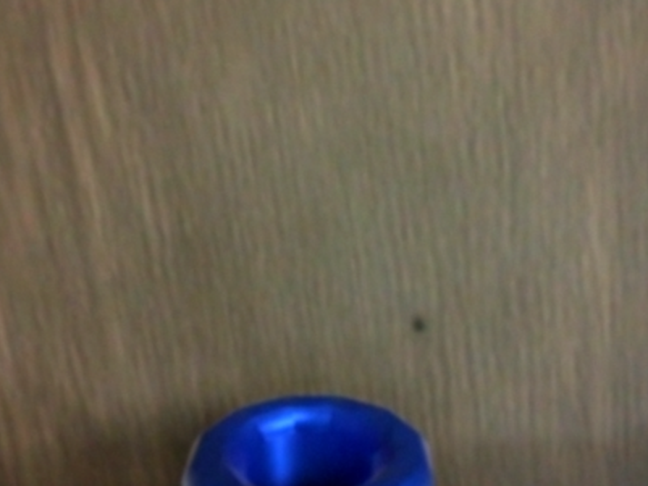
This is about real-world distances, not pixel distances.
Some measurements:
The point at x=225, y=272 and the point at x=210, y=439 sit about 3.1 cm from each other.
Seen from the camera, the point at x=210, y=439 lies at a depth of 9.1 cm.
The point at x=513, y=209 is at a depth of 11.5 cm.
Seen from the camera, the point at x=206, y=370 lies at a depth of 12.3 cm.
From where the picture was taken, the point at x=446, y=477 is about 12.8 cm away.
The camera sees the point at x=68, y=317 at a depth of 12.0 cm.
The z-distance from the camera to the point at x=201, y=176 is 11.4 cm.
